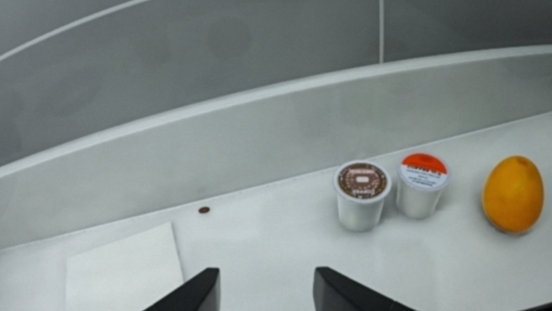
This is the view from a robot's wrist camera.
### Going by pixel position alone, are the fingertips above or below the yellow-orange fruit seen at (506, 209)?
Below

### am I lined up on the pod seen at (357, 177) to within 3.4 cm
No

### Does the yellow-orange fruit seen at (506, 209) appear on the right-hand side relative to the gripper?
Yes

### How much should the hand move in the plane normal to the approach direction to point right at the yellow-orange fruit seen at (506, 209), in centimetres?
Right 21.1 cm, down 1.9 cm

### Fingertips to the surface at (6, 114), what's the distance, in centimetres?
Approximately 29.1 cm

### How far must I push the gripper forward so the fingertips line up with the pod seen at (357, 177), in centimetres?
Approximately 16.7 cm

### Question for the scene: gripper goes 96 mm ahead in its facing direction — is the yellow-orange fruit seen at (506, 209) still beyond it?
Yes

